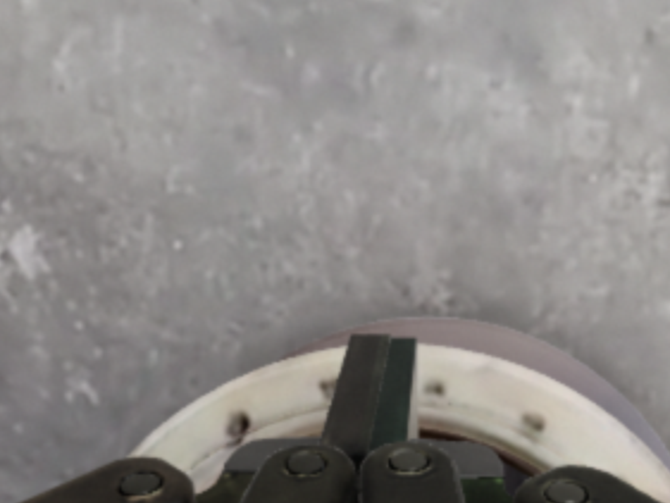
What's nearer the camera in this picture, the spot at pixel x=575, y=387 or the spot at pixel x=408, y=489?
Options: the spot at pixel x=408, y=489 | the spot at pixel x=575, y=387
the spot at pixel x=408, y=489
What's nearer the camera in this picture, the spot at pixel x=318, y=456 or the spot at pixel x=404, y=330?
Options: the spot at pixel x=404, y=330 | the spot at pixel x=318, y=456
the spot at pixel x=318, y=456
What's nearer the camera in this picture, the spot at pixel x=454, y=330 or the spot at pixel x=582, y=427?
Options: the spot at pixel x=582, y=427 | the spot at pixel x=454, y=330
the spot at pixel x=582, y=427
